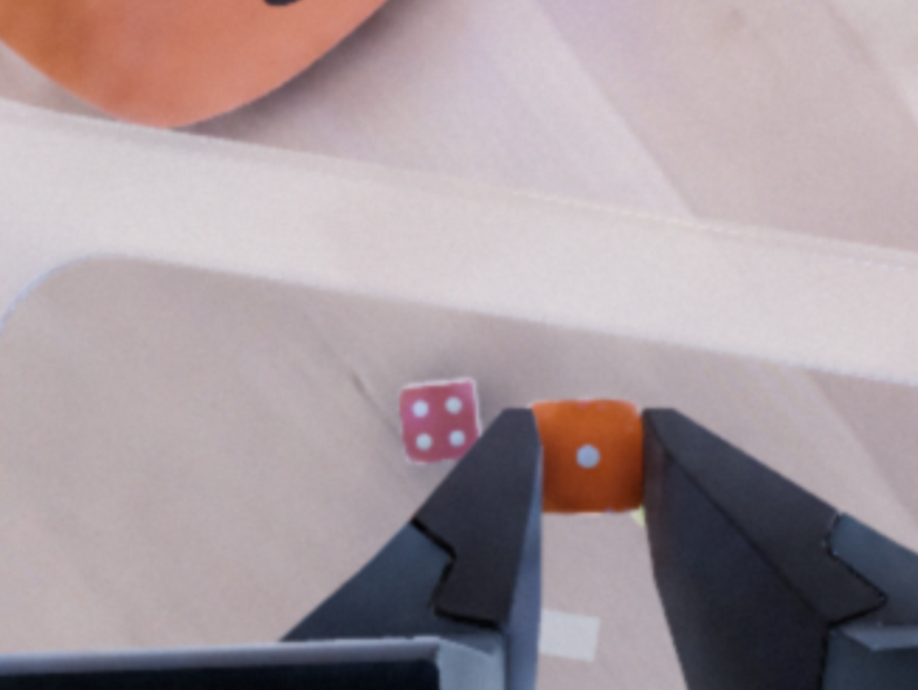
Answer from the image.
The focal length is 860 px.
the small red die @ (423, 426) ahead of fingertips along the approach axis = 3.8 centimetres.
the small red die @ (423, 426) left/right of gripper = Left.
